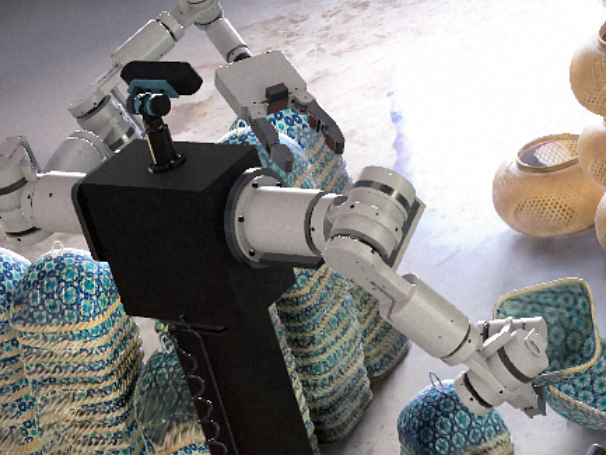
more distant of the spot at pixel <86, 307> / the spot at pixel <388, 181>: The spot at pixel <86, 307>.
farther one between the spot at pixel <115, 307> and the spot at pixel <400, 196>: The spot at pixel <115, 307>.
camera depth of the spot at pixel <494, 185>: 5.52 m.
estimated depth of the spot at pixel <592, 154>: 5.10 m.
the spot at pixel <491, 413> depth estimate: 4.62 m.
